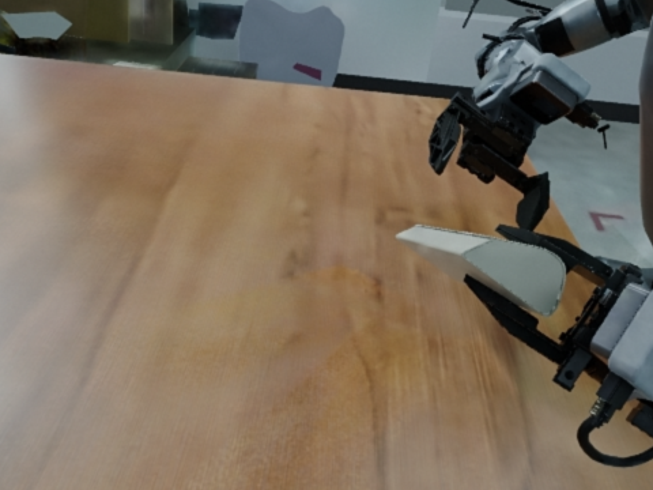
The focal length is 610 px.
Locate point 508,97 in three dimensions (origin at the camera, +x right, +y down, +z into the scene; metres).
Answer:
(0.165, -0.130, 0.530)

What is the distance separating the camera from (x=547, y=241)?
37.9 centimetres

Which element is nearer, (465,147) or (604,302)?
(604,302)

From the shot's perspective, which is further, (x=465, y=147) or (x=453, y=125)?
(x=465, y=147)

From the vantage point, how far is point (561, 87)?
48.1 centimetres

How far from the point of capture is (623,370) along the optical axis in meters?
0.293

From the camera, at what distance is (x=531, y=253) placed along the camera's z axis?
1.169 feet

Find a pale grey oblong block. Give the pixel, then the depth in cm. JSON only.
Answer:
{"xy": [528, 289], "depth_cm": 35.8}

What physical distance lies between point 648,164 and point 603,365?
1.242 feet

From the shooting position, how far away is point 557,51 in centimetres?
73.4

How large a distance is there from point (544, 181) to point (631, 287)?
0.230 metres

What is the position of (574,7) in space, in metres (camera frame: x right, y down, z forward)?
(0.294, -0.274, 0.696)

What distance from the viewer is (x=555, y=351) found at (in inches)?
14.76

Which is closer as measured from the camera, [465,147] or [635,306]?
[635,306]

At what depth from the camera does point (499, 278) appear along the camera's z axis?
0.355 meters

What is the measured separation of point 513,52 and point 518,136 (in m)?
0.143

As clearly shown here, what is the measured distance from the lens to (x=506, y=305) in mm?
379

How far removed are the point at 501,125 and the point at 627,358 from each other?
0.269 m
